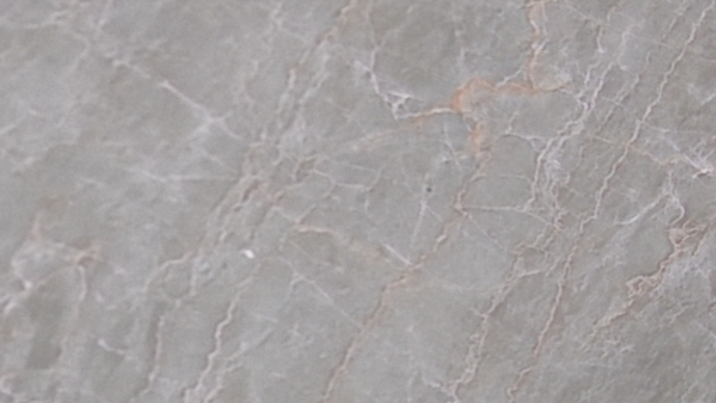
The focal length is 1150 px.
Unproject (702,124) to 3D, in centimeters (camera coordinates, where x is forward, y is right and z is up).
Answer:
(37.5, 11.5, 2.6)

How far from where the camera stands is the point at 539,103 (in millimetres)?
375

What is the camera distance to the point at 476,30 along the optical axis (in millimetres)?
389

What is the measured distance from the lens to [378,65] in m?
0.379

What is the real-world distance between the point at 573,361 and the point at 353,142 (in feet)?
0.318

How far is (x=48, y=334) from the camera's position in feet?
1.073

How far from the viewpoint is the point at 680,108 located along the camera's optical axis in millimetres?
377

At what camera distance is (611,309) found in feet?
1.114

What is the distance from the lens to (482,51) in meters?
0.384

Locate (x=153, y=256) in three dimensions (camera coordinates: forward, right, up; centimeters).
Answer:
(34.1, -5.9, -1.6)

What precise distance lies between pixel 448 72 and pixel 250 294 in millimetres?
102

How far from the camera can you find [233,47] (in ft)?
1.245

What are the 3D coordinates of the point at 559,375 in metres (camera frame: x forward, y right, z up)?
(0.328, 0.058, -0.050)

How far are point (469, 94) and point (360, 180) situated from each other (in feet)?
0.162

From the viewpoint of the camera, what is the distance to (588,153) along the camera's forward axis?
0.366 metres

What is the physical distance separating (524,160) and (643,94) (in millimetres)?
51

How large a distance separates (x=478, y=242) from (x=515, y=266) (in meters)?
0.014
